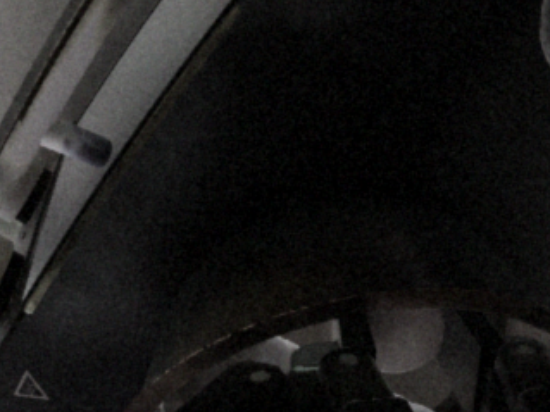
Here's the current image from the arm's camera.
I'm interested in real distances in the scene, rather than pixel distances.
Distance, the point at (366, 324) to the point at (276, 109)? A rough figure will do. Spell it out. seven centimetres
how far behind the point at (366, 324), depth-wise, is the point at (276, 109)? A rough figure will do. Spell it out. four centimetres
From the viewpoint of this shot, is the point at (476, 78) under 10 centimetres away? True or false? false
please estimate depth for the point at (242, 295)
A rough figure will do. Spell it out. fifteen centimetres
Tell me how far into the scene the point at (502, 254) sits, measured from the camera. A rough figure will do. Spell it out. twenty-one centimetres
From where this photo was taken, how far away is the point at (218, 81)? A rough figure will do. Spell it out. eighteen centimetres
Work out how far the point at (47, 318) is from the camera's viewpoint. A rough figure will do. Spell it out. twenty-one centimetres
